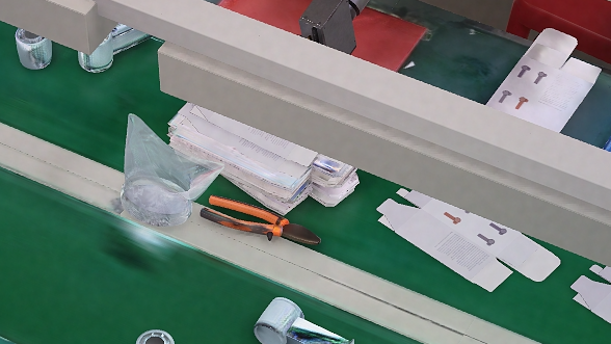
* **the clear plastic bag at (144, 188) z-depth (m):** 3.5
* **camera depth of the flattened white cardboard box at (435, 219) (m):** 3.5
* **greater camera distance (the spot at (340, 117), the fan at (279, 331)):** fan at (279, 331)
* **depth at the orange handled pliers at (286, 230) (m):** 3.5
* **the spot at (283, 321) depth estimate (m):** 3.3
